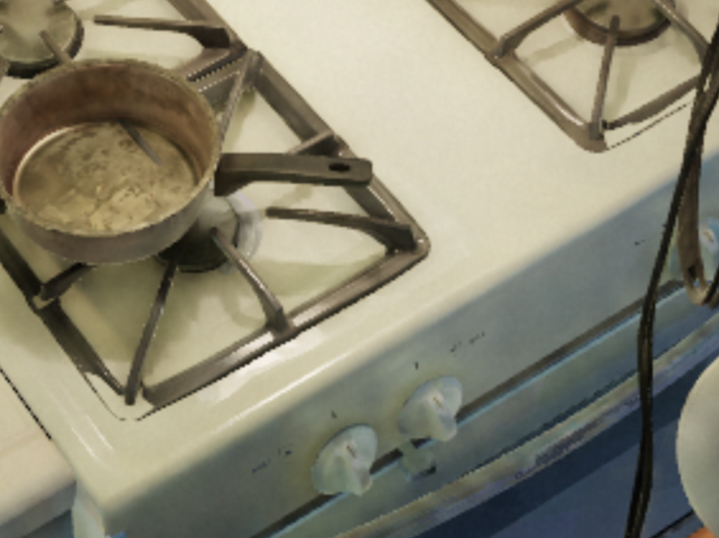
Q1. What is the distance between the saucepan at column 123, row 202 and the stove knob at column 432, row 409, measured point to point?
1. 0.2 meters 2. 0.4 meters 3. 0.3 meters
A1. 3. 0.3 meters

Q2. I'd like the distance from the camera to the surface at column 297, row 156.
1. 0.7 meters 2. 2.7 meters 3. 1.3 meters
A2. 3. 1.3 meters

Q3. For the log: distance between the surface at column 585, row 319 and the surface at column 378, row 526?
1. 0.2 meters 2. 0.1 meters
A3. 1. 0.2 meters

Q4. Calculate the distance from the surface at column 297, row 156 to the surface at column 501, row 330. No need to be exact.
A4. 0.2 meters

